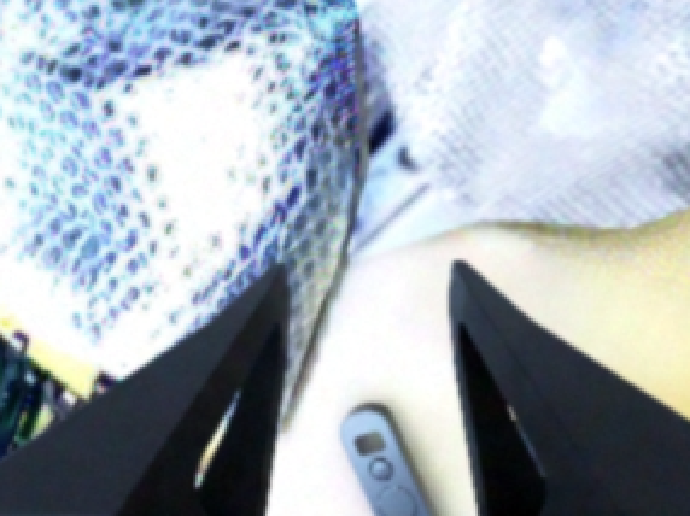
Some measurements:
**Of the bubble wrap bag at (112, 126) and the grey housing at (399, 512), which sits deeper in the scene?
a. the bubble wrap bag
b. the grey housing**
b

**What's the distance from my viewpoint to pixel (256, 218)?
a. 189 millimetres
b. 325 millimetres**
a

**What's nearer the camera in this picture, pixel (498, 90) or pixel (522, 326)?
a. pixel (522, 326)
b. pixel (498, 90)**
a

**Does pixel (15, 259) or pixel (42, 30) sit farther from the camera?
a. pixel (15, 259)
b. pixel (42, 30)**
a

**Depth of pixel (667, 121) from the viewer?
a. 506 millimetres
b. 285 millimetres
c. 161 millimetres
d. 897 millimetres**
c

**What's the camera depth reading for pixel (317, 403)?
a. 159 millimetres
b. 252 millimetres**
b

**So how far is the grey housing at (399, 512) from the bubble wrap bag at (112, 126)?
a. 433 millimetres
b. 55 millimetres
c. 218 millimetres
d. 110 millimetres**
c

